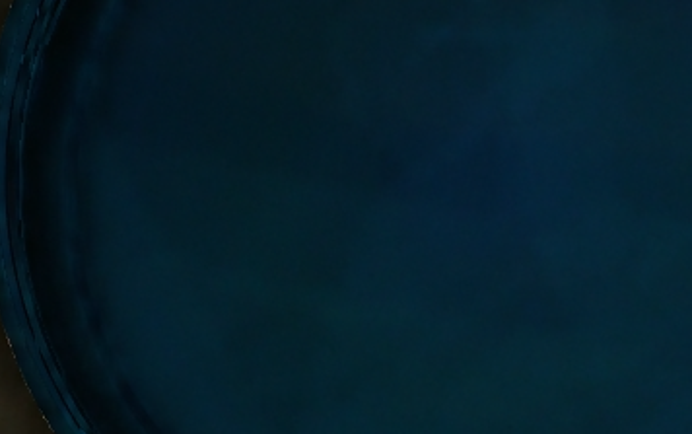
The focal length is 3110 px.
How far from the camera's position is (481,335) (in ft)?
1.001

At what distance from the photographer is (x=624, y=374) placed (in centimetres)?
30.4

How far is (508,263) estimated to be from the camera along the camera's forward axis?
30.6 centimetres

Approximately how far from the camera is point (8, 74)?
0.299m

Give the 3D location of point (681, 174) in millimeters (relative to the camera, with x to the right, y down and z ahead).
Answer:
(33, -4, 306)

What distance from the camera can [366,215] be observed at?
308 mm

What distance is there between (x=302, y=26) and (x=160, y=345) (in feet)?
0.114

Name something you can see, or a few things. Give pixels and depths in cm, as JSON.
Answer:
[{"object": "blue jar lid", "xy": [496, 275], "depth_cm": 30.6}]

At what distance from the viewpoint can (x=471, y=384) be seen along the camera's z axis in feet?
0.999

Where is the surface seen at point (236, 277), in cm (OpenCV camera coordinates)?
(-1.1, 0.6, 30.8)

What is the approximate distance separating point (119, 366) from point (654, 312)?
0.053 metres

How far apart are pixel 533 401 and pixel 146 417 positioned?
0.038 m

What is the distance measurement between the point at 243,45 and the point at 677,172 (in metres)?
0.045

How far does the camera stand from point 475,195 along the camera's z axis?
0.307 m

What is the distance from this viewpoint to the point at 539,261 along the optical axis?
0.306 metres
